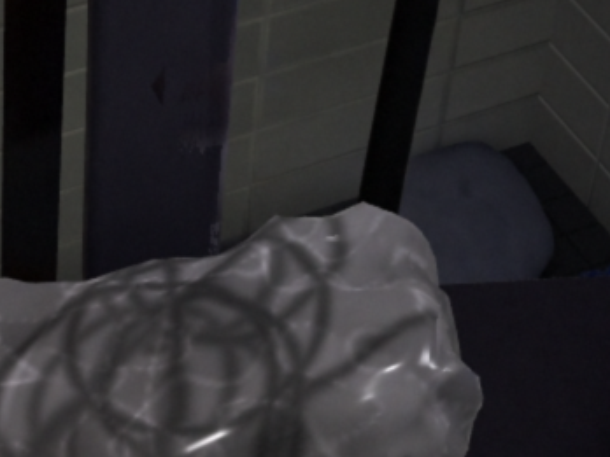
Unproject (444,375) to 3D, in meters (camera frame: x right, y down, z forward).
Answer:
(0.055, 0.059, 0.918)

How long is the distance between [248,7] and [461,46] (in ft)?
0.953

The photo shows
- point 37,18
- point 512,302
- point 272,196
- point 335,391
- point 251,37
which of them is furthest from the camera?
point 272,196

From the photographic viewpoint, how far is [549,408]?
107.1 cm

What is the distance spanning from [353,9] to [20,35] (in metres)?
1.289

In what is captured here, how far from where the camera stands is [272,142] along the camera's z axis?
2.325 meters

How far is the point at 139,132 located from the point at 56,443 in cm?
15.9

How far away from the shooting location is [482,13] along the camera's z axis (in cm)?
235.5

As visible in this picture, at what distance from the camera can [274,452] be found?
91.3 centimetres

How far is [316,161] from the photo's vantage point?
2.380m

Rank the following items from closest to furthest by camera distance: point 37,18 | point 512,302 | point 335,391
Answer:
point 335,391, point 37,18, point 512,302

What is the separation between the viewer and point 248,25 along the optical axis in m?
2.194

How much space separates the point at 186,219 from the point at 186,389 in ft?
0.473

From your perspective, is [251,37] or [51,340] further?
[251,37]

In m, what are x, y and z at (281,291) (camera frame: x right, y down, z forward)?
(-0.010, 0.026, 0.952)

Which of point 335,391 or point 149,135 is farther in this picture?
point 149,135

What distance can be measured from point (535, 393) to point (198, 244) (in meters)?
0.172

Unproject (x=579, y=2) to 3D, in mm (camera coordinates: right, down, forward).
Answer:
(280, -231, 2366)

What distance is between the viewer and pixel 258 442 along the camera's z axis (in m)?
0.914

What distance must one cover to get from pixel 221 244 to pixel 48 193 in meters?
1.335

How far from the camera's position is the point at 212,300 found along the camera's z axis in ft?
3.133

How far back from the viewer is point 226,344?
93.8cm

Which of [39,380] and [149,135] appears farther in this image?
[149,135]
